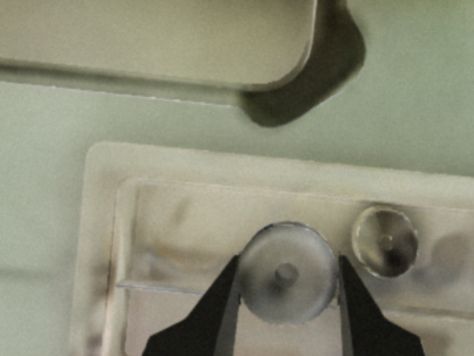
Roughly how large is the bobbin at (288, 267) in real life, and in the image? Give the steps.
Actual size ≈ 2.7 cm
Edge pixels: (288, 220), (288, 326)
Size in pixels = 326 - 220 = 106 px
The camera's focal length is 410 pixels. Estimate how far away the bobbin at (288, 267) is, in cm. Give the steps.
Depth = focal length * actual size / size in pixels = 410 * 2.7 / 106 = 10.4 cm
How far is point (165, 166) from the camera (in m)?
0.134
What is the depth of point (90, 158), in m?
0.134
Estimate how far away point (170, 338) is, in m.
0.074
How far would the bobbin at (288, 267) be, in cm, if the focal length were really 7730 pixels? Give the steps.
Depth = focal length * actual size / size in pixels = 7730 * 2.7 / 106 = 196.9 cm
